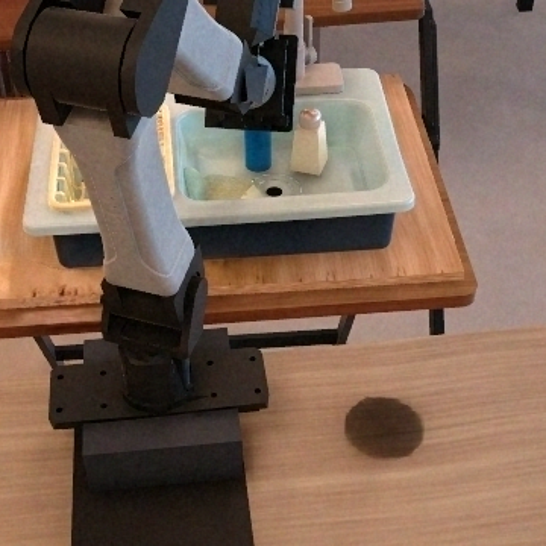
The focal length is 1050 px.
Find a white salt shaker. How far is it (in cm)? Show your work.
Position in the image: (313, 143)
Endpoints: (307, 172), (314, 107)
Size in pixels = sqrt((314 - 307)**2 + (172 - 107)**2) = 65 px
Physical size ~ 7.8 cm
Distance = focal length * physical size / size in pixels = 1050 * 7.8 / 65 = 126.0 cm
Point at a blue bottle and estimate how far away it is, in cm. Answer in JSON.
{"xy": [257, 161], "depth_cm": 119.4}
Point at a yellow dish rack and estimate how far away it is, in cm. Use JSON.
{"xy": [55, 160], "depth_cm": 113.7}
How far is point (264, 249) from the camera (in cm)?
112.8
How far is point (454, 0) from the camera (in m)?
2.951
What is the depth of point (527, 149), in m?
2.426
